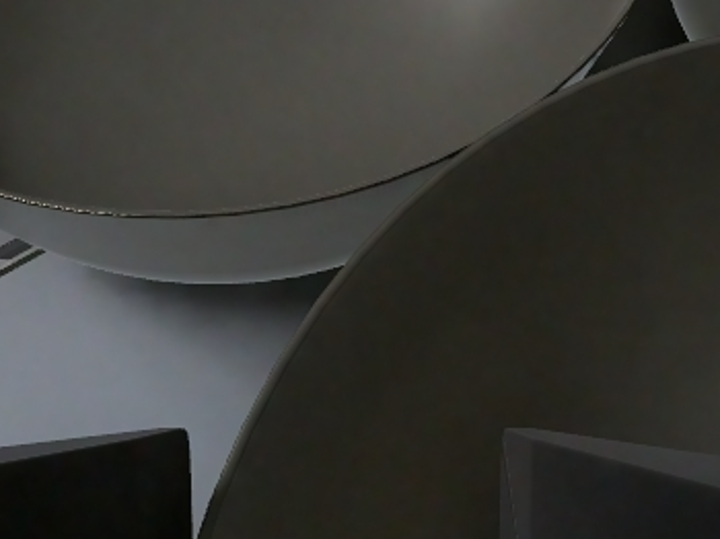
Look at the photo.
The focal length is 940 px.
(1) How far off is the spot at column 124, row 492 from whoever took this picture? (in m) Leave out the unit.
Solution: 0.063
(2) Taking depth into account, what's the distance between the spot at column 132, row 79 and the spot at column 264, row 58? (in m) Leave out the unit.
Solution: 0.023
(3) how about the spot at column 247, row 110, is it farther than 0.093 m from the camera
Solution: yes
